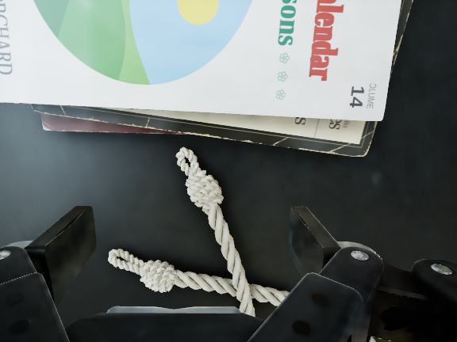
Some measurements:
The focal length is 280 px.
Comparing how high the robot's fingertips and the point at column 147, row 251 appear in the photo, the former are higher.
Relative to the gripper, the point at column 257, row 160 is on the right.
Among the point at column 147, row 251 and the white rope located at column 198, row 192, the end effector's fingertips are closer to the white rope located at column 198, row 192.
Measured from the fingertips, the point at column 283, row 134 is 6.2 cm away.
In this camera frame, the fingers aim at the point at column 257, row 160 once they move up.
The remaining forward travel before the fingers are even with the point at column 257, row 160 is 5.2 cm.
